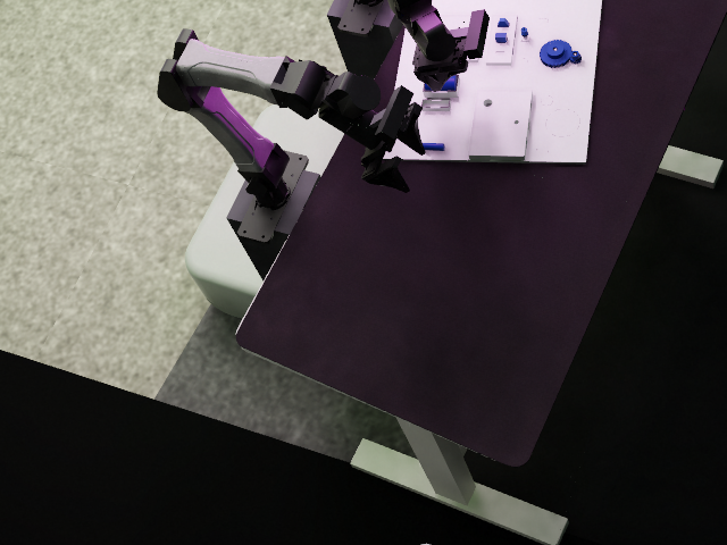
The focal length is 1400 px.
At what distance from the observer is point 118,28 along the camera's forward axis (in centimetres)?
397.7

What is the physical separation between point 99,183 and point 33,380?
581 millimetres

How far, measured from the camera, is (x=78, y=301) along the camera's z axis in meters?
3.562

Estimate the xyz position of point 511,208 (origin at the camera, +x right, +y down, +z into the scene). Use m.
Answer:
(0.271, -0.117, 2.553)

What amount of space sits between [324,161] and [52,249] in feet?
2.678

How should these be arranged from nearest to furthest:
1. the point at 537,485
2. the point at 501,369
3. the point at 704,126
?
1. the point at 501,369
2. the point at 537,485
3. the point at 704,126

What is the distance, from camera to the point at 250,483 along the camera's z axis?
10.539 feet

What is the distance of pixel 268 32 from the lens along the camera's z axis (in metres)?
3.854

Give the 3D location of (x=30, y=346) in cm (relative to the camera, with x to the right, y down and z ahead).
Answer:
(-84.2, 18.8, 352.8)

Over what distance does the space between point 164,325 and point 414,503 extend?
807mm

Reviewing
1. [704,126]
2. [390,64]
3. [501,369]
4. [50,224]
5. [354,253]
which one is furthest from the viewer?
[50,224]

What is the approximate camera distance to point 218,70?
227.9cm

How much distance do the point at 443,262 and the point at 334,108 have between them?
1.425ft

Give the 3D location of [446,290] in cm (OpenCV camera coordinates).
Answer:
(14.9, 3.2, 250.0)

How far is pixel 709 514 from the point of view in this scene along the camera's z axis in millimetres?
2957

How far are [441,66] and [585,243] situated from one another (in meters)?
0.409

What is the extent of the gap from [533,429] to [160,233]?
60.94 inches

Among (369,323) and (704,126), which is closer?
(369,323)

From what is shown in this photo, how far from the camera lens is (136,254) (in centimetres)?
359.2

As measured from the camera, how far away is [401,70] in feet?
9.011

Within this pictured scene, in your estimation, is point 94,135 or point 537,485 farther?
point 94,135

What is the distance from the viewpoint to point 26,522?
3285 millimetres
